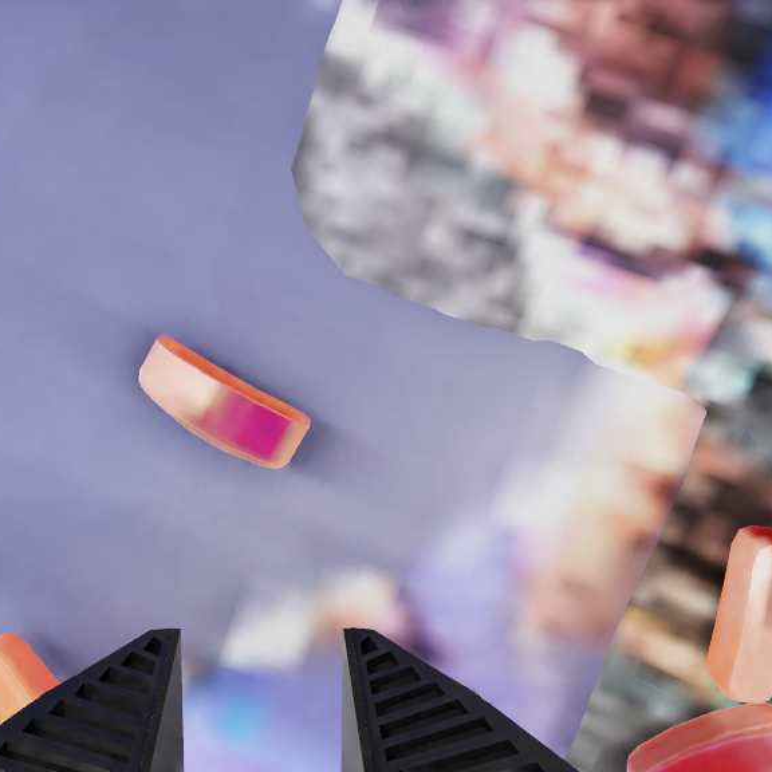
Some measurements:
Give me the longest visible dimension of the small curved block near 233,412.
Approx. 3.3 centimetres.
